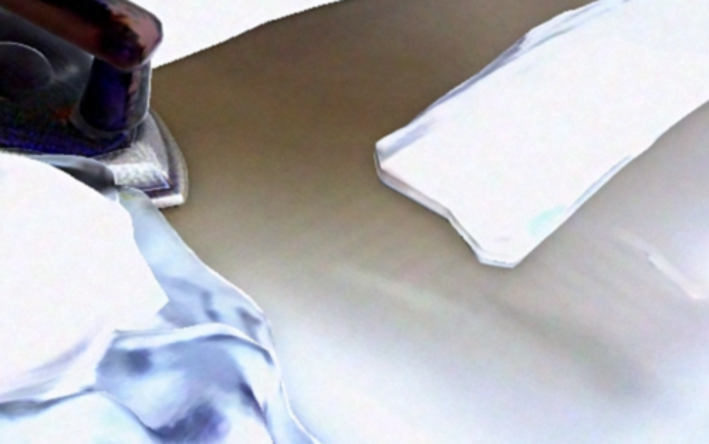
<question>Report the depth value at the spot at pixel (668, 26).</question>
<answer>0.982 m</answer>
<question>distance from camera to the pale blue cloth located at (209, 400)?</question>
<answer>0.575 m</answer>
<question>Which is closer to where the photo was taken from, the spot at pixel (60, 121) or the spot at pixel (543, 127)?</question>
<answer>the spot at pixel (60, 121)</answer>
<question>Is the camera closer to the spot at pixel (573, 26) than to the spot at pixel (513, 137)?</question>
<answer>no</answer>
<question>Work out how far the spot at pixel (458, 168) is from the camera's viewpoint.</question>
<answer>0.788 m</answer>
